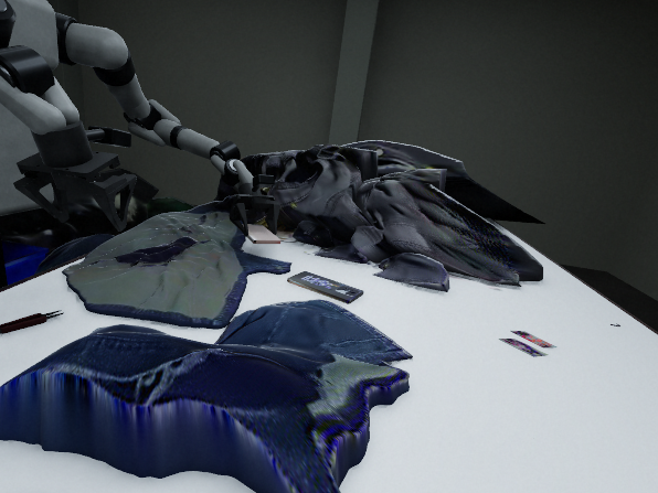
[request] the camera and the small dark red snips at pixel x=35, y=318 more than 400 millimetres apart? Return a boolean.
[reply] true
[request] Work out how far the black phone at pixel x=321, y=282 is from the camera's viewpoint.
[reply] approximately 876 millimetres
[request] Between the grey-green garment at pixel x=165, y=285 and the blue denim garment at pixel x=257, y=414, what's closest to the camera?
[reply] the blue denim garment
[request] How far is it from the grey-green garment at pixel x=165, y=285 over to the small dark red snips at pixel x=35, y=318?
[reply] approximately 200 millimetres
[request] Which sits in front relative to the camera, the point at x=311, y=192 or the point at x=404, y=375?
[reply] the point at x=404, y=375
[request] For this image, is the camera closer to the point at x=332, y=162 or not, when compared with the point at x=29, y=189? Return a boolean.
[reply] false
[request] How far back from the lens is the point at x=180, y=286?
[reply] approximately 750 millimetres
